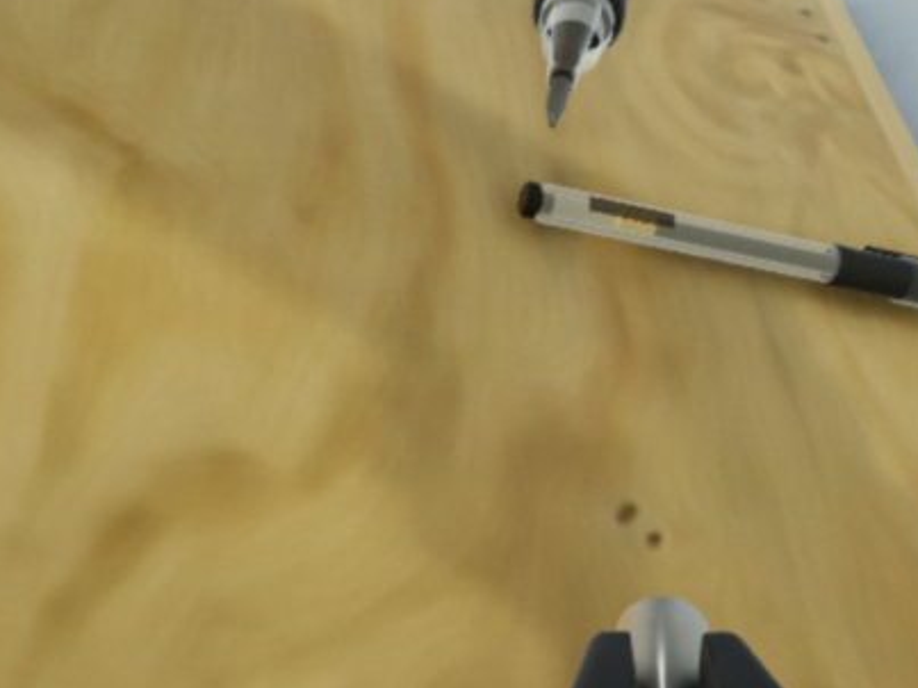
Input: How long is a straight line from the fingertips to the clear pen seen at (695,238) (centimetres)? Number only.
Output: 19.4
